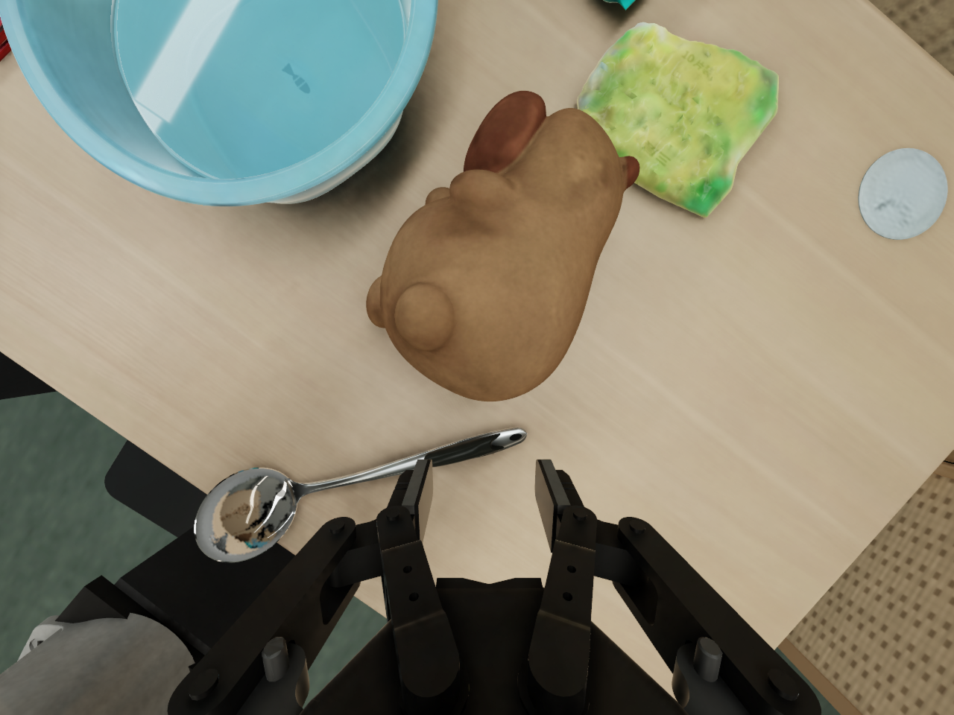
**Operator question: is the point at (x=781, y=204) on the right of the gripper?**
Yes

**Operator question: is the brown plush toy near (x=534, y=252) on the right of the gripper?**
Yes

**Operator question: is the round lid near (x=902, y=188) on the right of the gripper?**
Yes

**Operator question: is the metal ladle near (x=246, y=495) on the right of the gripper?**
No

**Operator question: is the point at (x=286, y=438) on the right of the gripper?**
No

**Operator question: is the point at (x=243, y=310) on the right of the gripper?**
No

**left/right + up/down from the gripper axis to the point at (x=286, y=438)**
7.1 inches left and 1.9 inches down

